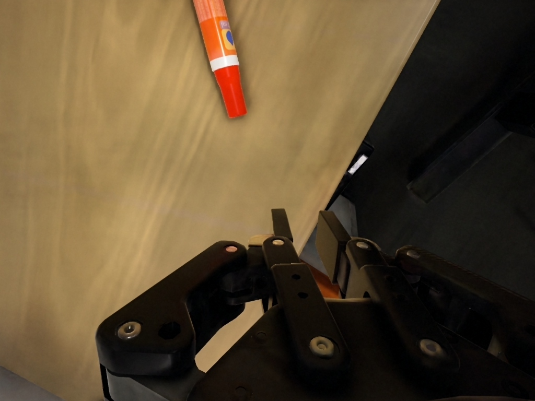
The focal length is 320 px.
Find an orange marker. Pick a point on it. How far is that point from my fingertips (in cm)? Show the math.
Where the fingertips would meet: pixel (300, 226), depth ≈ 17.4 cm
Orange marker: pixel (215, 38), depth ≈ 17.4 cm
Ahead = object depth - fingertip depth = 17.4 - 17.4 = 0.0 cm
Right of the fingertips ≈ -4.6 cm
Down from the fingertips ≈ -10.2 cm
Straight-line distance = √(ahead² + right² + down²) = √(0.0² + (-4.6)² + (-10.2)²) = 11.2 cm
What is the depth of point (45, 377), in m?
0.341
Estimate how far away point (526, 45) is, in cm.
81.7
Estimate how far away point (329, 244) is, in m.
0.150
